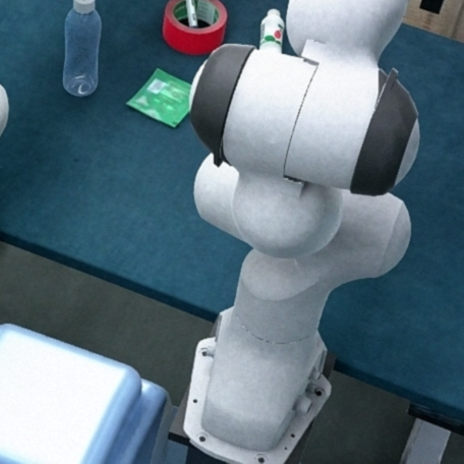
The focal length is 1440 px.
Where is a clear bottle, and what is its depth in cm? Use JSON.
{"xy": [81, 49], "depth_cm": 217.3}
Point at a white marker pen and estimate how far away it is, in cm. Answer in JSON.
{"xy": [191, 0], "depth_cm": 234.0}
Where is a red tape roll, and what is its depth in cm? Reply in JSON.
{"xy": [204, 6], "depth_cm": 236.6}
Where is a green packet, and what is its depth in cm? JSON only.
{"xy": [174, 103], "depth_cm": 224.9}
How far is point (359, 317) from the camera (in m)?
2.013
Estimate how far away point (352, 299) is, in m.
2.033
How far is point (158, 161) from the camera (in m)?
2.179
